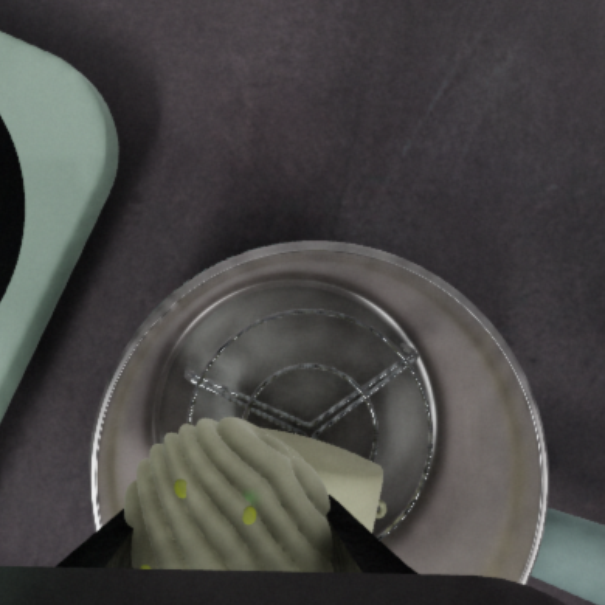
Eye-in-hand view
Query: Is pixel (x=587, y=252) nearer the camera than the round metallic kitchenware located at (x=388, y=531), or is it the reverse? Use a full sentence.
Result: Depth-wise, of pixel (x=587, y=252) and the round metallic kitchenware located at (x=388, y=531), the nearer is the round metallic kitchenware located at (x=388, y=531).
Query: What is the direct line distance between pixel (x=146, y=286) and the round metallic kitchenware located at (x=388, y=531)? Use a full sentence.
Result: Measured point to point, pixel (x=146, y=286) and the round metallic kitchenware located at (x=388, y=531) are 15.4 cm apart.
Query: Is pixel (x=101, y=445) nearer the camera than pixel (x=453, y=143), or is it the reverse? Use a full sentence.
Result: Pixel (x=101, y=445) and pixel (x=453, y=143) differ in depth, and the closer of them is pixel (x=101, y=445).
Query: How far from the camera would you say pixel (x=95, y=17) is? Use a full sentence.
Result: The picture puts pixel (x=95, y=17) at a depth of 27.6 cm.
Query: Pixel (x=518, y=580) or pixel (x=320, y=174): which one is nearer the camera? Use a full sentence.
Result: Comparing how far pixel (x=518, y=580) and pixel (x=320, y=174) are from the camera, the nearer is pixel (x=518, y=580).
